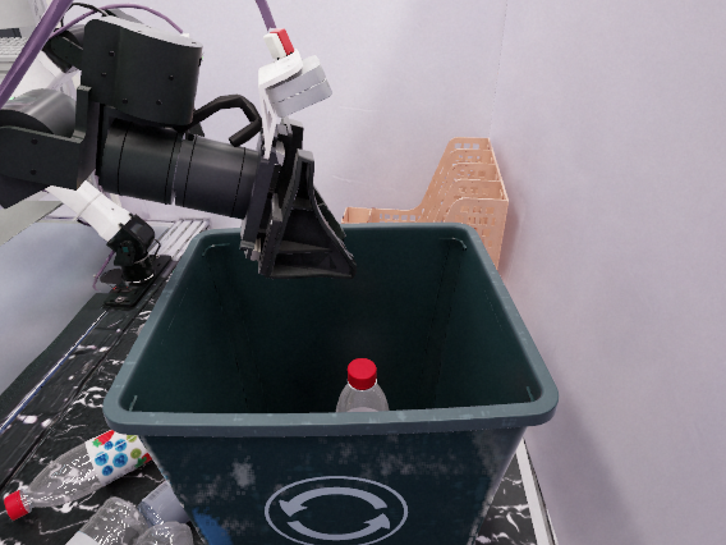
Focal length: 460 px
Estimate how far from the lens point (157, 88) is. Its depth is about 295 millimeters.
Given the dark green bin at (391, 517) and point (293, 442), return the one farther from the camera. the dark green bin at (391, 517)
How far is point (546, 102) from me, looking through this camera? Around 659 millimeters.
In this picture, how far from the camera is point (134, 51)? I'd estimate 282 millimeters.
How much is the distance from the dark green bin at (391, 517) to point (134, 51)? ~397 millimeters
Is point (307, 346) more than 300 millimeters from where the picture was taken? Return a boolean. True
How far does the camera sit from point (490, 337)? I'd estimate 425 millimeters.
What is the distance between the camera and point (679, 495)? Approximately 391 millimeters.
